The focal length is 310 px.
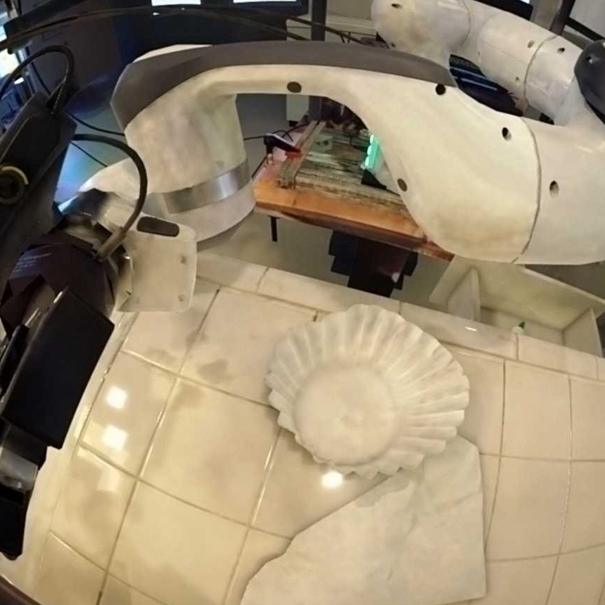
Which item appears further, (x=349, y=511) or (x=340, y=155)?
(x=340, y=155)

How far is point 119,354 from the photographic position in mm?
295

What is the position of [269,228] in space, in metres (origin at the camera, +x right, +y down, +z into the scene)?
(-0.177, -0.396, 1.651)

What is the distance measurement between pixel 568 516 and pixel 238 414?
0.38 meters

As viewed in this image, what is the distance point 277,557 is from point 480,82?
3.279 feet

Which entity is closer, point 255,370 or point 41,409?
point 41,409

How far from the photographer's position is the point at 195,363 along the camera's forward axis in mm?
295

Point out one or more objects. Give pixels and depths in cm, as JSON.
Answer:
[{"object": "white fluted container", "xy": [382, 405], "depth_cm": 27.6}, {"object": "paper towel", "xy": [371, 563], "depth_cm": 18.9}]

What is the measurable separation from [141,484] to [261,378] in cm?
15.8

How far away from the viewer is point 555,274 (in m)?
1.10

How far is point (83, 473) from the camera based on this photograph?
8.84 inches

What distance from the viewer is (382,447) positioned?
0.26m

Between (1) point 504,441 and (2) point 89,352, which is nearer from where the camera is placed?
(2) point 89,352

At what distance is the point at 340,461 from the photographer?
0.25 m

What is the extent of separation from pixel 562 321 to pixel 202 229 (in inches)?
26.94

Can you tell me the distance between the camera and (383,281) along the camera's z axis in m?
0.72

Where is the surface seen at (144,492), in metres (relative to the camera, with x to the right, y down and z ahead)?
(-0.144, 0.174, 0.224)

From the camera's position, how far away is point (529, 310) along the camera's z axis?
509 mm
